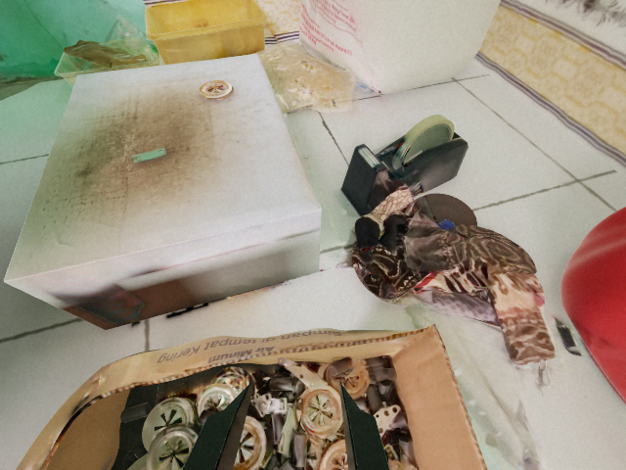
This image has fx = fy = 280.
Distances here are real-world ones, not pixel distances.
The straight-line distance between pixel (253, 230) and pixel (195, 13) is 0.583 metres.
The slotted disc at (328, 427) lies at roughly 0.221 metres from the camera.
The image puts the cardboard box at (417, 373) at a depth of 0.204 metres.
